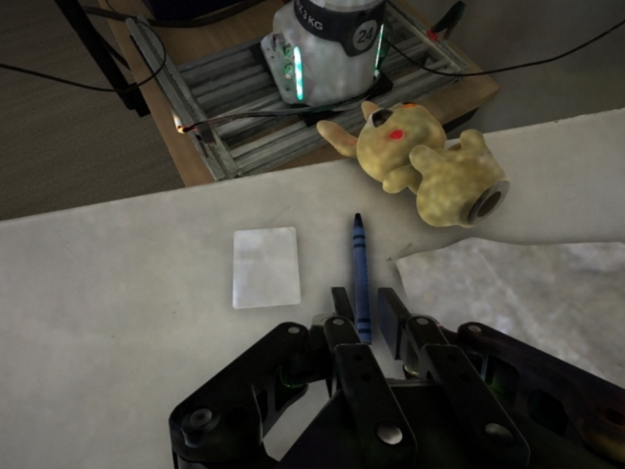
Pixel <431, 20> sits 1479 millimetres from the camera.
The camera sees the white rectangular tile at <267, 254> at a depth of 193 millimetres.
A straight line from the yellow toy at <399, 129> to the blue drawing utensil at <365, 335> would be 122 millimetres long.
The estimated depth of the yellow toy at <399, 129> from the camera is 185 millimetres.
The range from the camera to the blue drawing utensil at <365, 335> is 169 millimetres.
Between pixel <346, 72> and pixel <360, 199>, the one that comes first in depth is pixel <360, 199>.
From the camera's viewpoint, the farther of pixel <117, 146> and pixel <141, 371> is pixel <117, 146>.
